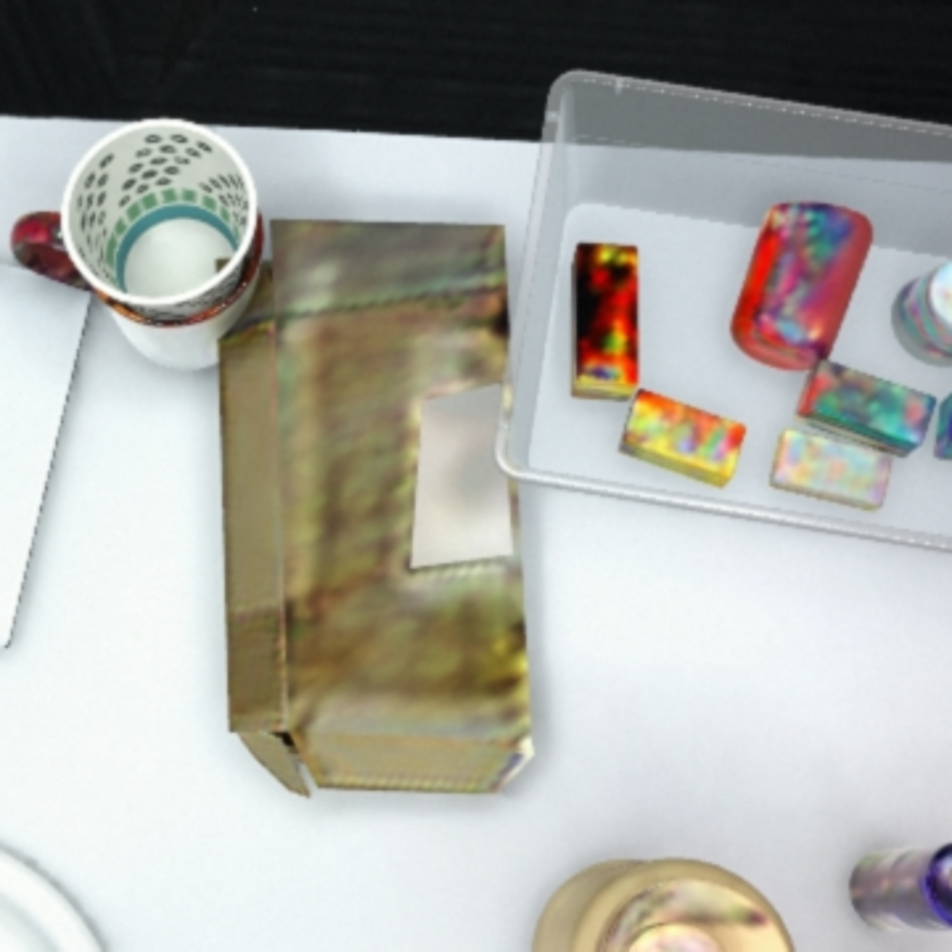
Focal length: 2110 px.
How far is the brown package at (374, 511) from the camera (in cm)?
101.8
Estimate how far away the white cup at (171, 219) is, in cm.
97.1
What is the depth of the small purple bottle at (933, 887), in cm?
95.7
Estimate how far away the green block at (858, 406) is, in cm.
102.3
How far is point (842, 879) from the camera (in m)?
1.032
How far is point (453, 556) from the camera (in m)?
1.006
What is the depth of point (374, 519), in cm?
100.1
